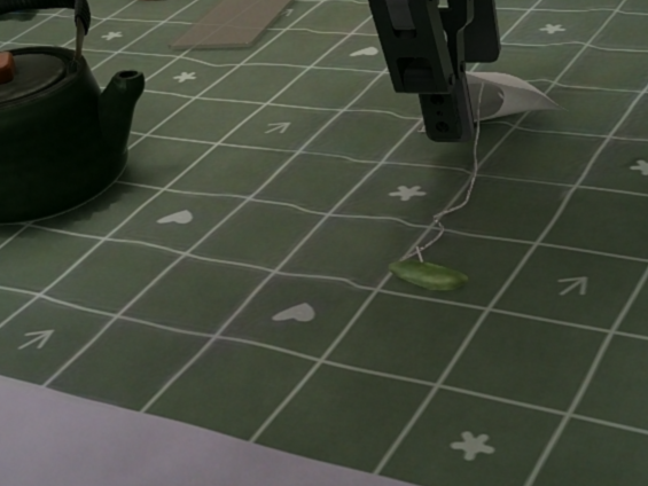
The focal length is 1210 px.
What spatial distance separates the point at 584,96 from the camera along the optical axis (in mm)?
610

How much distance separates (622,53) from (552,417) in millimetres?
303

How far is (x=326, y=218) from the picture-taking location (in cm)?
54.3

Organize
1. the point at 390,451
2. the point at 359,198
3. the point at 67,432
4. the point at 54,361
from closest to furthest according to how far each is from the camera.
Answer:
the point at 390,451
the point at 67,432
the point at 54,361
the point at 359,198

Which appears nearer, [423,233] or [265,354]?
[265,354]

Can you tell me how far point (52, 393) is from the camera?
460 millimetres

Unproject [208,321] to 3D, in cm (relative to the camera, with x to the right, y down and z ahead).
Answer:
(-4.6, 3.2, 48.6)

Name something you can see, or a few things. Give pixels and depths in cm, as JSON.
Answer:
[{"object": "translucent card holder", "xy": [250, 23], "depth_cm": 76.0}, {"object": "dark green pot", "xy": [67, 159], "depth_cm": 56.8}]

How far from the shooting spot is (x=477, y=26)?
0.599 meters

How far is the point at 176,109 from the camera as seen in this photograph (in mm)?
672

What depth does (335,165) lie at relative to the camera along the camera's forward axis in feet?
1.921

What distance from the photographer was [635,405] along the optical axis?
0.404 meters

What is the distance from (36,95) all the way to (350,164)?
150mm

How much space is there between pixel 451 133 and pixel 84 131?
17.3 cm

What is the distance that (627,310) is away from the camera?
0.450m

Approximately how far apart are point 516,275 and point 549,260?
1.6 centimetres

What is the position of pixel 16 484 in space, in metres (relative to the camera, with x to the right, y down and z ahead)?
(-0.106, 0.083, 0.417)

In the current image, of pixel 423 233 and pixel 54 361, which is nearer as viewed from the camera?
pixel 54 361
